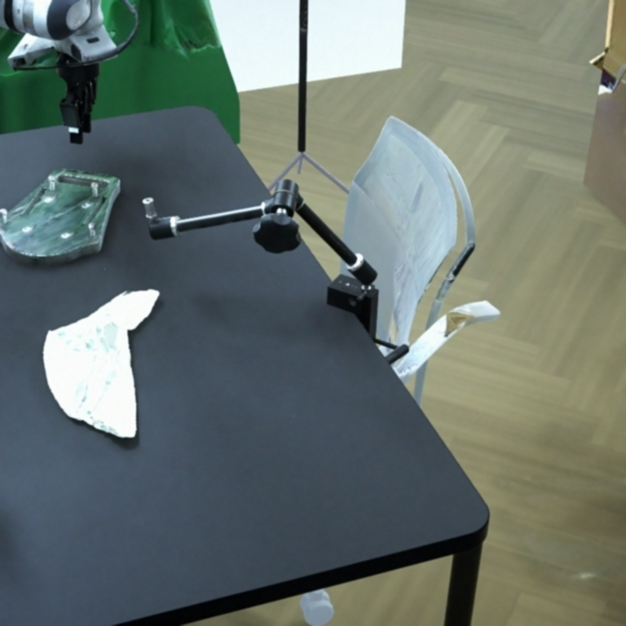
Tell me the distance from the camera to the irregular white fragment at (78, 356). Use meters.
2.4 m
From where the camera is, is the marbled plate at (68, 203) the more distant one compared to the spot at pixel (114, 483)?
Yes
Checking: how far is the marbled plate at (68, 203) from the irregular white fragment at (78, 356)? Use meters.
0.4 m
